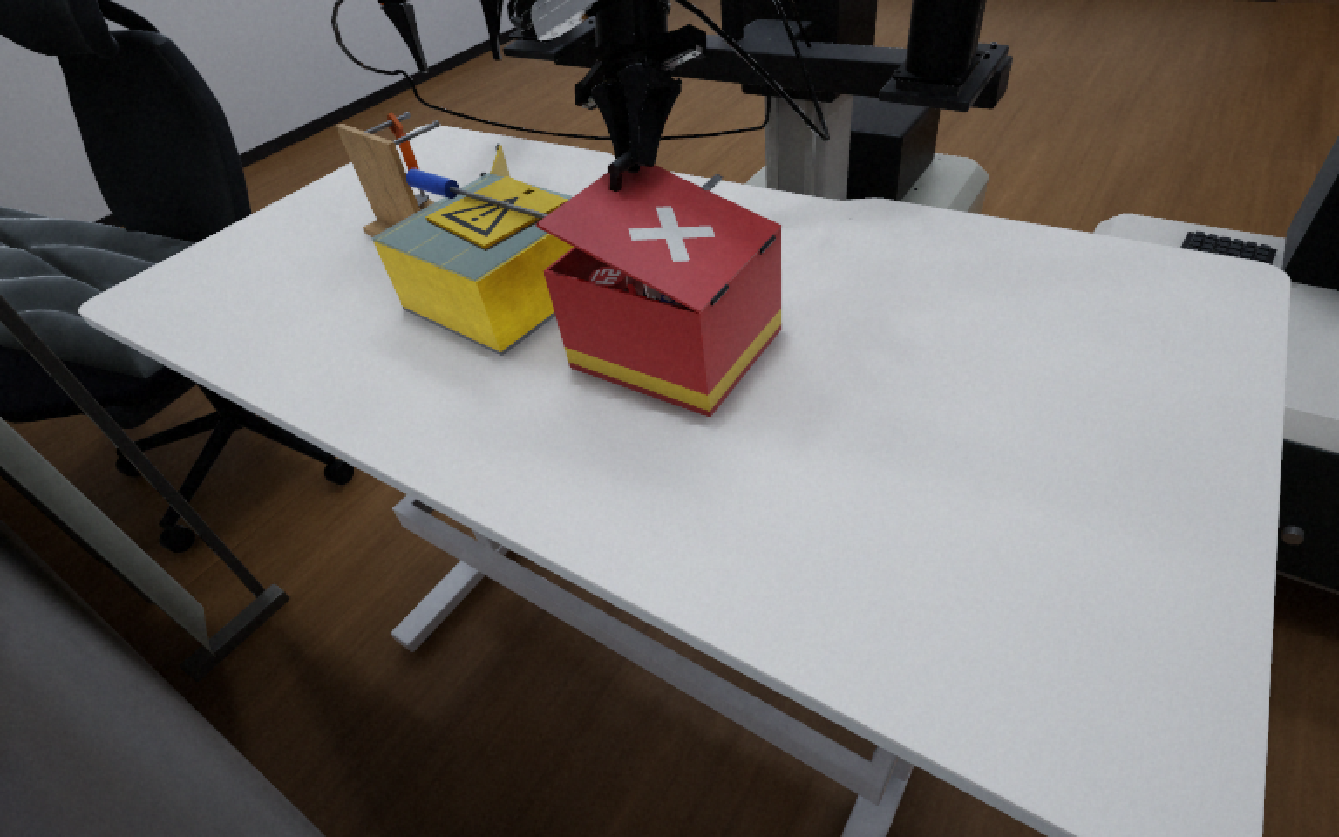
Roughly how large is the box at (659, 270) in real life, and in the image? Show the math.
Real size ≈ 19.0 cm
Edge pixels: (620, 385), (691, 181)
Size in pixels = √((691 - 620)² + (385 - 181)²) = 216 px
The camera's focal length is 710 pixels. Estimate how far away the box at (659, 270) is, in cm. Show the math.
Distance = focal length × real size / size in pixels = 710 × 19.0 / 216 = 62.5 cm
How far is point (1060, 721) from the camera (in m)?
0.40
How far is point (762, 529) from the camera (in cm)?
51.3
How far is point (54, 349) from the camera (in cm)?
133.5
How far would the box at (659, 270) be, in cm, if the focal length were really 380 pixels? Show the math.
Distance = focal length × real size / size in pixels = 380 × 19.0 / 216 = 33.4 cm
